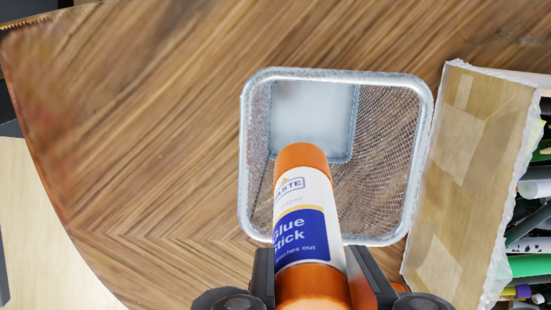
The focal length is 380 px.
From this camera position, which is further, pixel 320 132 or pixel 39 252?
pixel 39 252

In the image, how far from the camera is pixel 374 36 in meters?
0.289

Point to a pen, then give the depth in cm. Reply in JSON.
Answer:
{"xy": [541, 216], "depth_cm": 27.6}

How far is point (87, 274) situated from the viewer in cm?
156.6

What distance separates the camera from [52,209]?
146.7 centimetres

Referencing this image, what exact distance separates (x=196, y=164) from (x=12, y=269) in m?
1.658

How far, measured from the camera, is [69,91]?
11.78 inches

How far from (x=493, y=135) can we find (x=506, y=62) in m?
0.104

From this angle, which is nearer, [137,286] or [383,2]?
[383,2]

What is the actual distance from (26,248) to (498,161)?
1763mm

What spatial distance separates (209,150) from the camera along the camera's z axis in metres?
0.317

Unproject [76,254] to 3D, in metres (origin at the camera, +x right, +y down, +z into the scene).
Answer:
(-0.805, 0.402, 1.534)

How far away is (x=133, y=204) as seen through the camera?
332mm

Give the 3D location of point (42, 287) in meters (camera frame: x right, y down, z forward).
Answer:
(-0.971, 0.552, 1.583)

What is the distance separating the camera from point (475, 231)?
0.802ft

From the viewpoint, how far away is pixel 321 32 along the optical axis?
0.943 feet

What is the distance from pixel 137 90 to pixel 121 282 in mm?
184

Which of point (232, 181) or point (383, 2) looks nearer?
point (383, 2)
